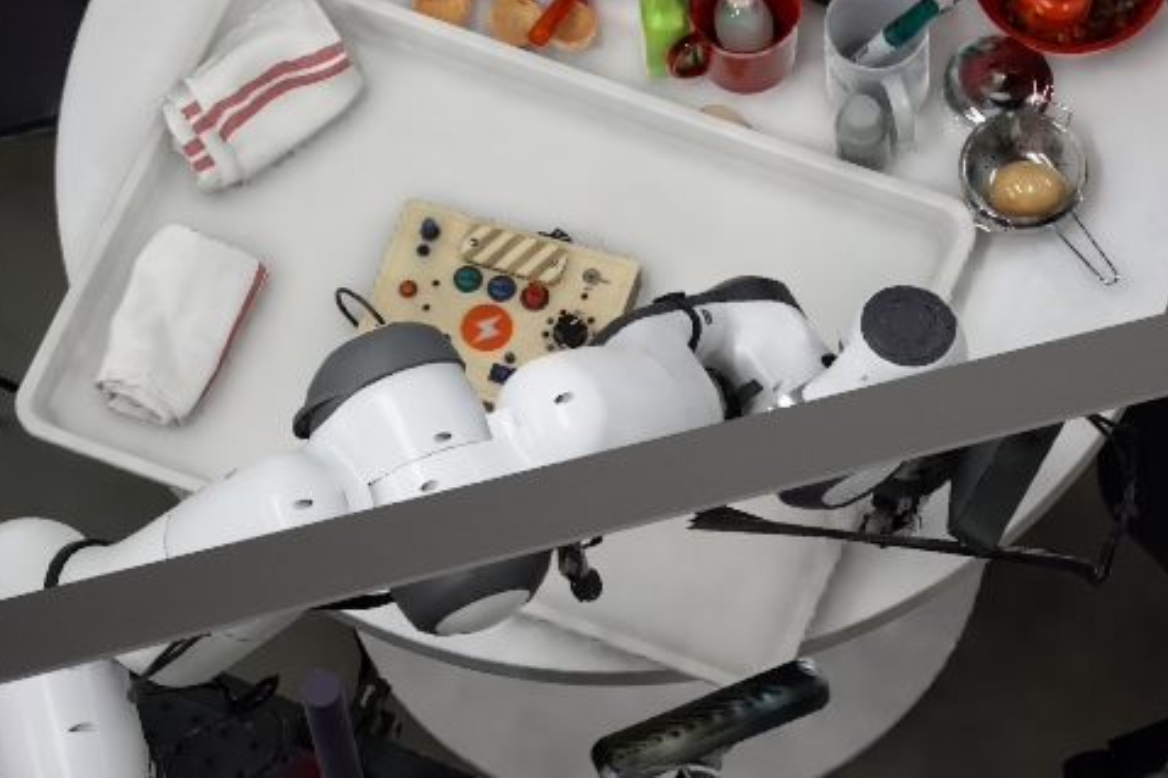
[INFO] the folded white towel seen at 174,289 width: 9cm
[INFO] the steel colander depth: 464cm
[INFO] est. length of the folded white towel seen at 174,289: 15cm
[INFO] the striped white towel seen at 257,67 span across: 10cm
[INFO] viewer distance to the striped white towel seen at 257,67: 463cm
